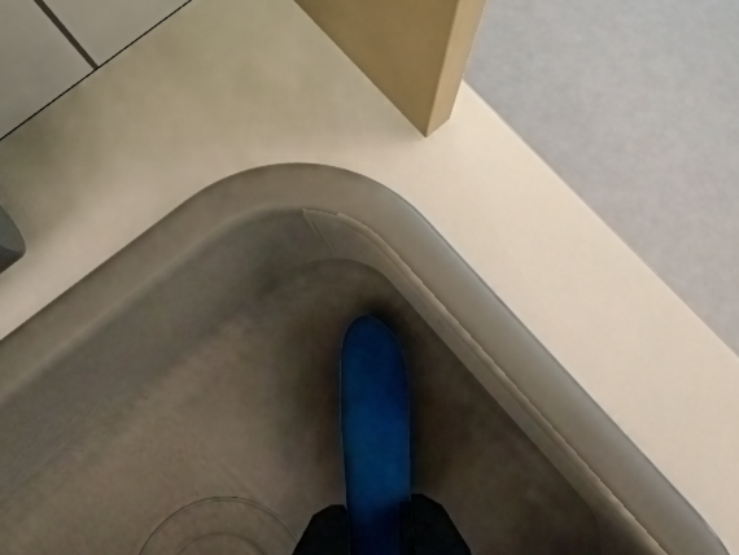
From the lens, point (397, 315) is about 0.210 m away.
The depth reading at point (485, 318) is 0.142 m.
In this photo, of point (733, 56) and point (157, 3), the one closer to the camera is point (157, 3).
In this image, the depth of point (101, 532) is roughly 0.200 m.
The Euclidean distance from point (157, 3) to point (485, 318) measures 0.122 m.
